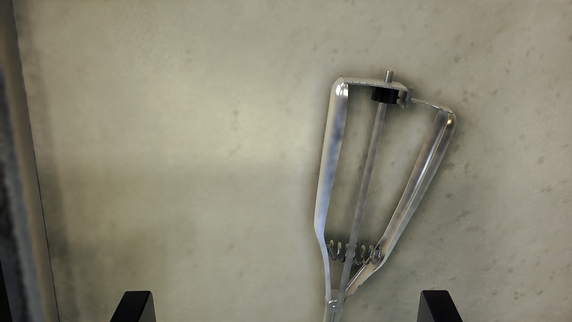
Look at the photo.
Checking alignment with the silver scoop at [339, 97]: does the arm go left or right?
right
Project the fingertip-to-silver scoop vector onto the approach axis: how long is it?
around 9.4 cm
How much should the hand move up or down, in its own frame, to line up with the silver scoop?
up by 3.5 cm
The point at [358, 208] closer than 14 cm to the fingertips?
yep
fingertips to the point at [64, 75], forward component along the tool axis only?
around 10.3 cm
The gripper must shift which way to line up with the point at [254, 128], left or right?
left
